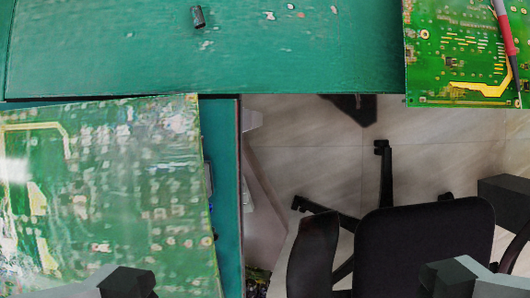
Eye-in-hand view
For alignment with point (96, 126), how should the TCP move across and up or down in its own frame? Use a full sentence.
In the end effector's frame, pointing the fingers straight at point (96, 126) calls for a shift of 15.0 centimeters left and 4.3 centimeters up.
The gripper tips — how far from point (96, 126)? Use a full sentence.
Right now, point (96, 126) is 21.1 centimeters from the gripper tips.
